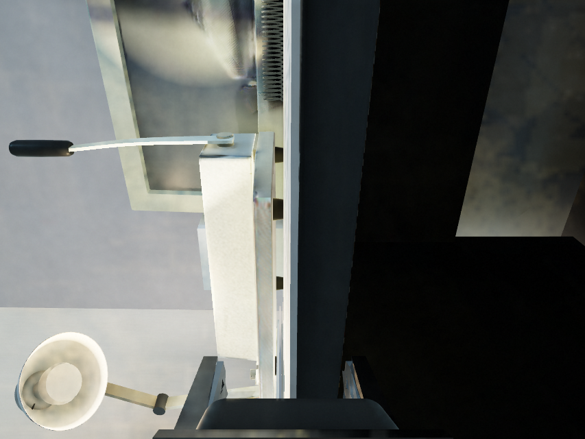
Estimate the distance from the camera to the desk lamp located at (65, 367).

Close to 23.3 inches.

Work out how far the black spiral binding coils located at (273, 73) is from the camera's viewpoint.

Depth: 22.9 inches.

In this picture, how far from the camera is the punch machine located at (234, 179)?

About 21.7 inches.

What depth would a depth sensor at the camera report for the spot at (160, 62)?

I'd say 24.6 inches.

